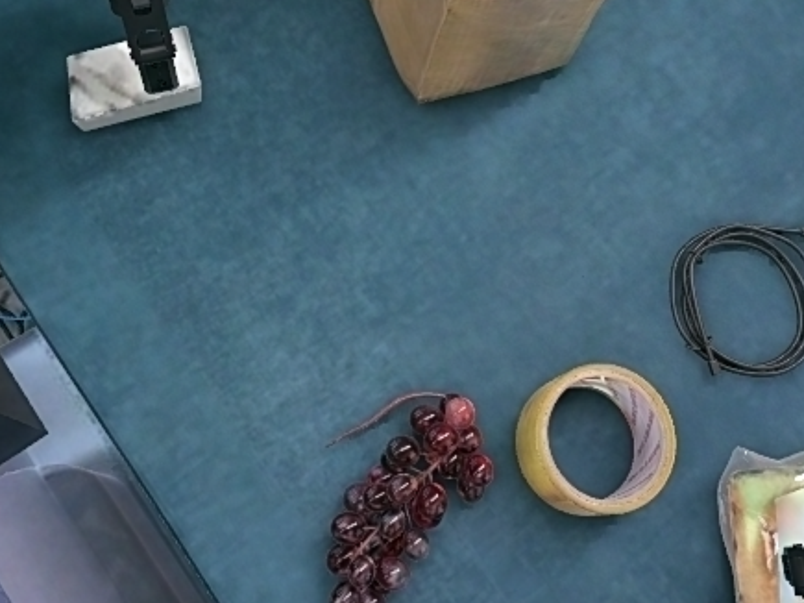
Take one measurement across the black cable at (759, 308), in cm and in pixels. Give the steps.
Actual size: about 11.2 cm
Edge pixels: (759, 226), (759, 377)
Apparent size = 377 - 226 = 151 px
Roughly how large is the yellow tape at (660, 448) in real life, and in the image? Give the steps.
Actual size: about 10.1 cm
Edge pixels: (516, 439), (674, 439)
Apparent size = 674 - 516 = 158 px
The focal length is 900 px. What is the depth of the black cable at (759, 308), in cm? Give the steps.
Distance from the camera = focal length * actual size / apparent size = 900 * 11.2 / 151 = 66.8 cm
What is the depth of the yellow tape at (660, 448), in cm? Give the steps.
Distance from the camera = focal length * actual size / apparent size = 900 * 10.1 / 158 = 57.5 cm
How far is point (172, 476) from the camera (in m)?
0.566
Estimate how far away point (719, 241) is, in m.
0.675
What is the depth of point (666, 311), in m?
0.659
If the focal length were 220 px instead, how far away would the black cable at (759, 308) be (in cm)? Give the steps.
Distance from the camera = focal length * actual size / apparent size = 220 * 11.2 / 151 = 16.3 cm
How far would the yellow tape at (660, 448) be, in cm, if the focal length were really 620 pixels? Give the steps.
Distance from the camera = focal length * actual size / apparent size = 620 * 10.1 / 158 = 39.6 cm
